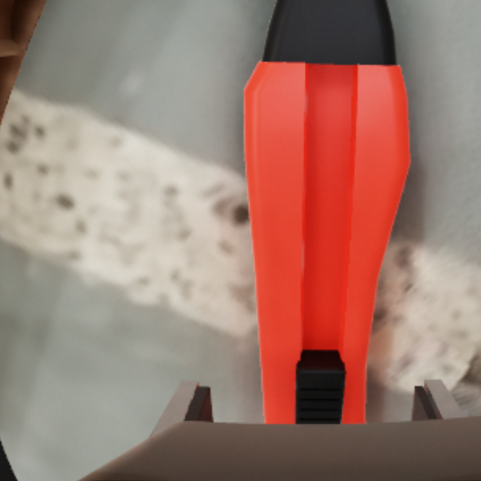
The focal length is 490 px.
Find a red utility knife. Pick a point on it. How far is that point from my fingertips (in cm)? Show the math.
Where the fingertips would meet: pixel (312, 408), depth ~ 11.1 cm
Red utility knife: pixel (317, 138), depth ~ 10.2 cm
Ahead = object depth - fingertip depth = 10.2 - 11.1 = -0.9 cm
Right of the fingertips ~ 0.1 cm
Down from the fingertips ~ -6.2 cm
Total distance = sqrt(ahead**2 + right**2 + down**2) = sqrt((-0.9)**2 + 0.1**2 + (-6.2)**2) = 6.3 cm
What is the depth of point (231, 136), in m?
0.11
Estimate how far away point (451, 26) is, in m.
0.10
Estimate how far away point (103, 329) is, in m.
0.13
